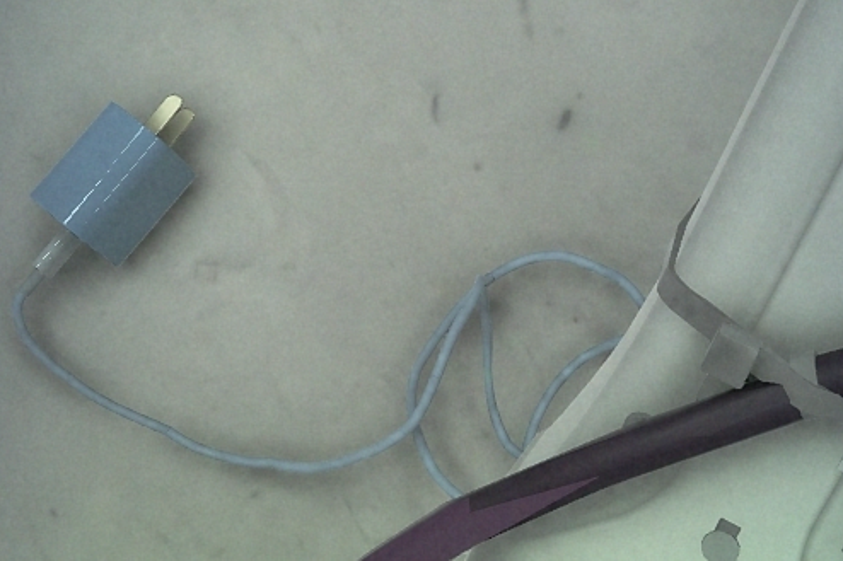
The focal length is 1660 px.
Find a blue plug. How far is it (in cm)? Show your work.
Pixel: (103, 171)
Endpoints: (72, 233), (182, 104)
Size in the image = sqrt((182 - 72)**2 + (233 - 104)**2) = 170 px
Real size ~ 5.8 cm
Distance = focal length * real size / size in the image = 1660 * 5.8 / 170 = 56.6 cm
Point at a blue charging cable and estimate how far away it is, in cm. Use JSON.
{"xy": [451, 319], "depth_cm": 54.8}
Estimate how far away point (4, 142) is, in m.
0.594
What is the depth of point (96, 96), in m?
0.595
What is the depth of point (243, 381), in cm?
57.0
